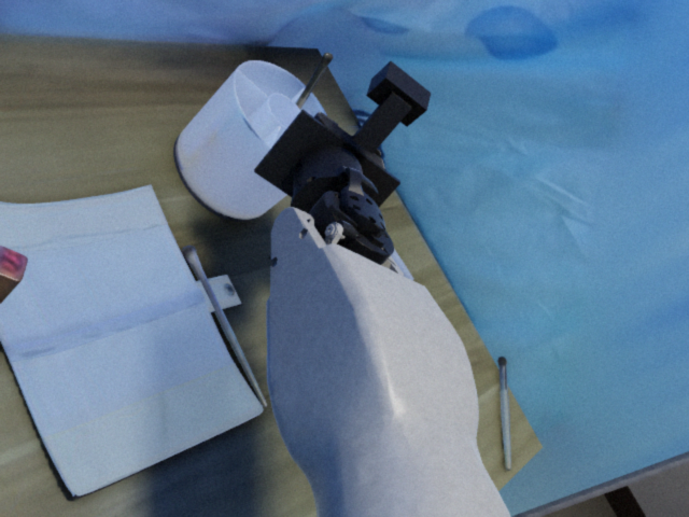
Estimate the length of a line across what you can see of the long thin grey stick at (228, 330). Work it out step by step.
Physical size ≈ 16.2 cm
Endpoints: (186, 246), (266, 406)
Size in pixels = √((266 - 186)² + (406 - 246)²) = 179 px
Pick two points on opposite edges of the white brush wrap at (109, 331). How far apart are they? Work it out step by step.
Physical size ≈ 22.5 cm
Endpoints: (49, 202), (168, 458)
Size in pixels = √((168 - 49)² + (458 - 202)²) = 282 px
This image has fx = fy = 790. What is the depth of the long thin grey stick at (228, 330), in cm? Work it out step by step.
Distance = focal length × physical size / size in pixels = 790 × 16.2 / 179 = 71.5 cm
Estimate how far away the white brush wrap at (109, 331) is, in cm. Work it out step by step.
Distance = focal length × physical size / size in pixels = 790 × 22.5 / 282 = 63.0 cm
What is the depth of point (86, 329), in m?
0.60
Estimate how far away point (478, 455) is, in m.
0.42
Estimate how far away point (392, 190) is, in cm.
65.5
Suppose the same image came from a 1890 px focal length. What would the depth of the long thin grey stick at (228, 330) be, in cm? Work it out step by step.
Distance = focal length × physical size / size in pixels = 1890 × 16.2 / 179 = 171.1 cm
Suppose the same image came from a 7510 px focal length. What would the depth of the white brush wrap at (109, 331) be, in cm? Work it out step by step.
Distance = focal length × physical size / size in pixels = 7510 × 22.5 / 282 = 599.2 cm
